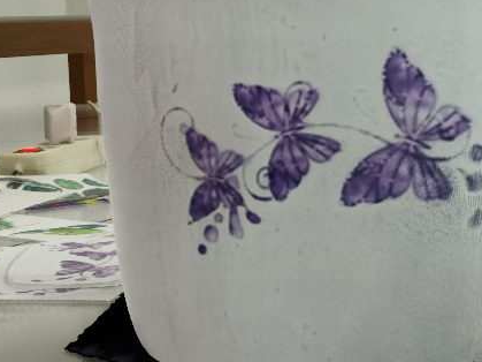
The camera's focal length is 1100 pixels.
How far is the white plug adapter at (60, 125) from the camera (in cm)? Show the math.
Physical size ≈ 4.9 cm
Edge pixels: (60, 103), (60, 144)
Size in the image = 144 - 103 = 41 px
Distance = focal length · physical size / size in the image = 1100 · 4.9 / 41 = 131.5 cm
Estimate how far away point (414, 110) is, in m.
0.464
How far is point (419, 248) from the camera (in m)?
0.471
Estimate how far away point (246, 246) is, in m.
0.478
